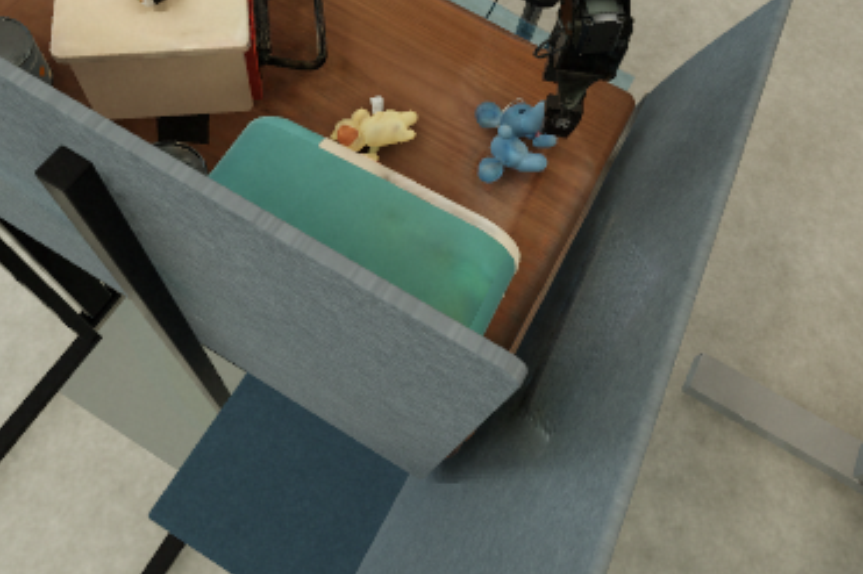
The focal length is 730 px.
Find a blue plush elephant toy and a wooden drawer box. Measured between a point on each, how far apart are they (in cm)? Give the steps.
Blue plush elephant toy: at (512, 122), depth ≈ 66.3 cm
Wooden drawer box: at (159, 77), depth ≈ 60.3 cm
Offset in the image plane ≈ 29.9 cm
Depth offset = 66.3 - 60.3 = 6.0 cm
Straight-line distance = sqrt(offset in the image plane^2 + depth offset^2) = sqrt(29.9^2 + 6.0^2) = 30.5 cm
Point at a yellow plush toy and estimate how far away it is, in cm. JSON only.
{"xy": [354, 128], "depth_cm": 63.8}
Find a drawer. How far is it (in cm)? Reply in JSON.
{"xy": [261, 49], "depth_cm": 65.0}
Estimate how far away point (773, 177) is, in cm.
149.5
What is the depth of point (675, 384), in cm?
127.3
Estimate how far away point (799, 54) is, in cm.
165.8
